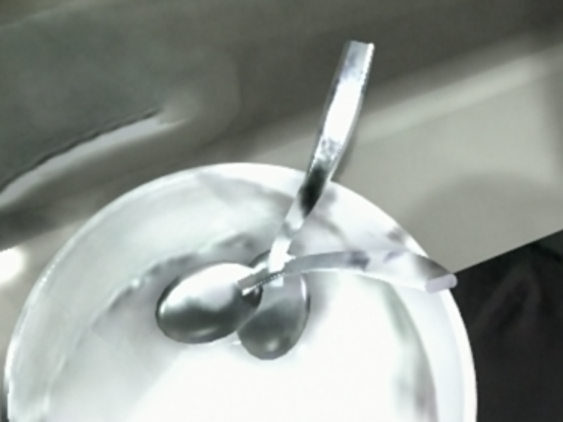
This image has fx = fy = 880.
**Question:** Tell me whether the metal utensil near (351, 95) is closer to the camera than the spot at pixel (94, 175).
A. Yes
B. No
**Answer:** A. Yes

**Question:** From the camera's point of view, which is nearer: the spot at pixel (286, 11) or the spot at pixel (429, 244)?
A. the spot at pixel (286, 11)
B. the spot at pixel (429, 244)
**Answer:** A. the spot at pixel (286, 11)

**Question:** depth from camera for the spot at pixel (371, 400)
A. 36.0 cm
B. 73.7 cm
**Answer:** A. 36.0 cm

